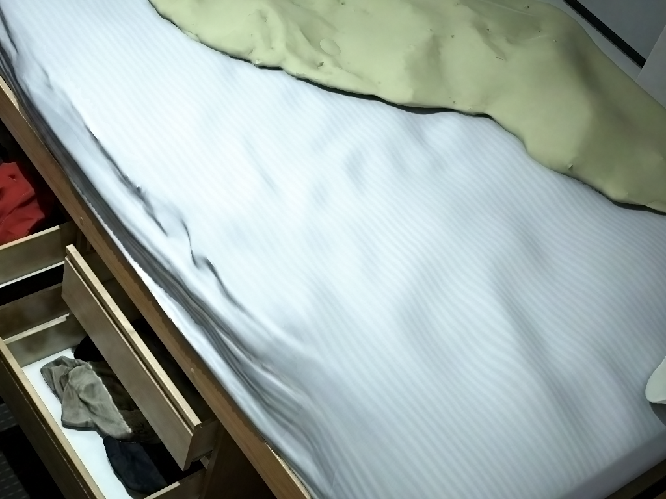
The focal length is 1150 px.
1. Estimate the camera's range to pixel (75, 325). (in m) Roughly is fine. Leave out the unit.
3.2
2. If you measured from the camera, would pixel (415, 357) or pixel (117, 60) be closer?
pixel (415, 357)
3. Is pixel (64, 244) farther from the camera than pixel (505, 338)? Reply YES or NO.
YES
